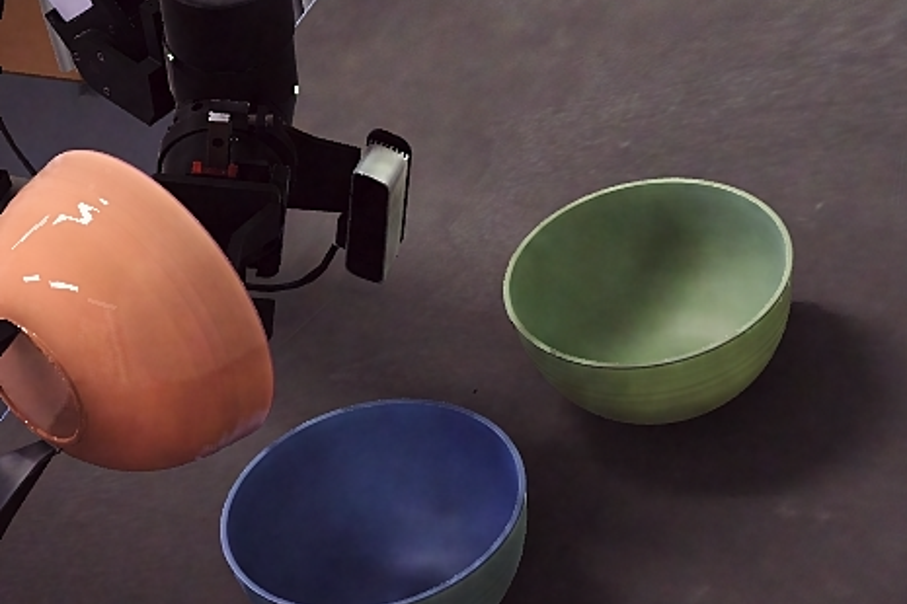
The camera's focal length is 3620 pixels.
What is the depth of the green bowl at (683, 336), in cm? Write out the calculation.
Actual size ≈ 14.7 cm
Edges: (505, 301), (791, 301)
Size in pixels = 791 - 505 = 286 px
Depth = focal length · actual size / size in pixels = 3620 · 14.7 / 286 = 186.1 cm
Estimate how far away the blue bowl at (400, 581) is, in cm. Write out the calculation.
Actual size ≈ 14.7 cm
Edges: (220, 532), (526, 532)
Size in pixels = 526 - 220 = 306 px
Depth = focal length · actual size / size in pixels = 3620 · 14.7 / 306 = 173.9 cm
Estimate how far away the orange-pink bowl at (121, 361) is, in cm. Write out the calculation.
Actual size ≈ 13.0 cm
Edges: (137, 169), (137, 471)
Size in pixels = 471 - 169 = 302 px
Depth = focal length · actual size / size in pixels = 3620 · 13.0 / 302 = 155.8 cm
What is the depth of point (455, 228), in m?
1.989
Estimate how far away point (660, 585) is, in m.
1.747
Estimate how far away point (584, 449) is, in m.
1.832
